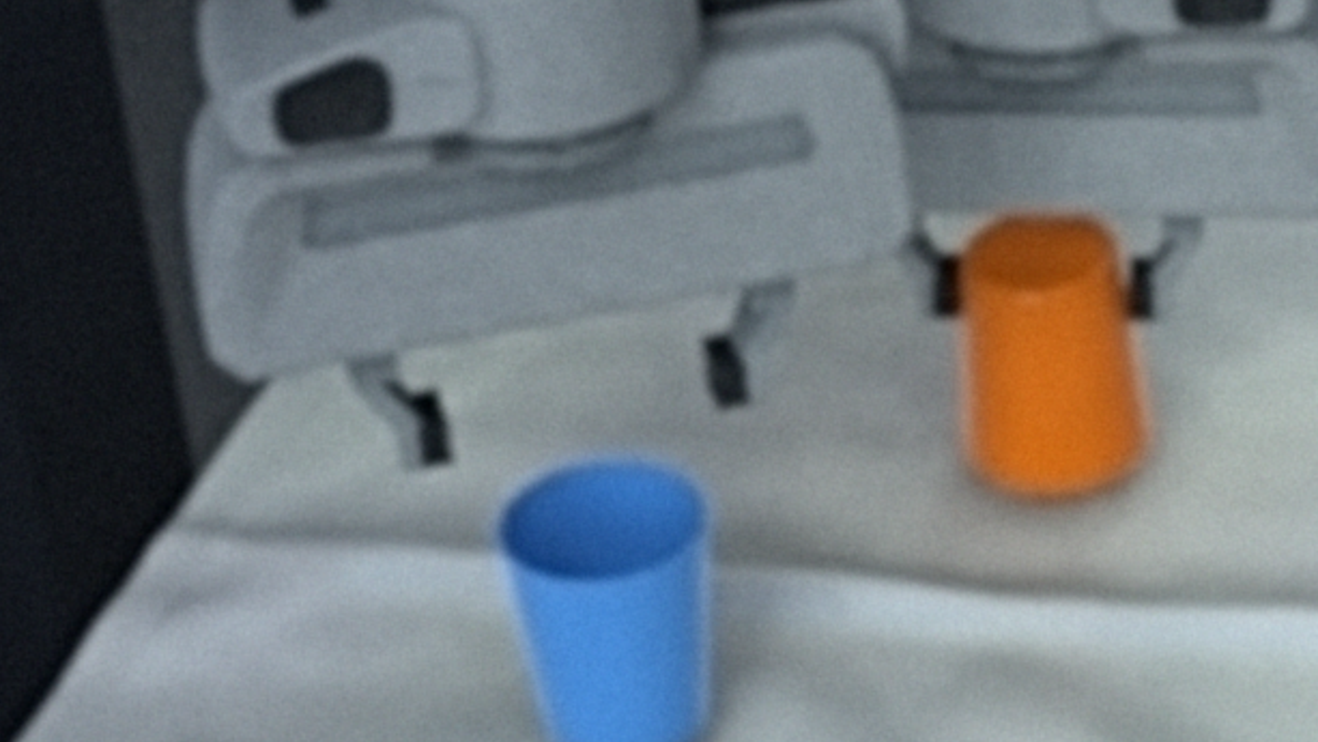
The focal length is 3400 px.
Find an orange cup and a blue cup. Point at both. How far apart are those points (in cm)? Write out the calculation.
Orange cup: at (1065, 435), depth ~ 114.4 cm
Blue cup: at (622, 611), depth ~ 100.5 cm
Gap in the image plane ~ 14.1 cm
Depth gap = 114.4 - 100.5 = 13.9 cm
Straight-line distance = sqrt(gap in the image plane**2 + depth gap**2) = sqrt(14.1**2 + 13.9**2) = 19.8 cm
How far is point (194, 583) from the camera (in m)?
1.139
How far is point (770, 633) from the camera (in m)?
1.113
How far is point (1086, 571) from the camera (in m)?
1.138
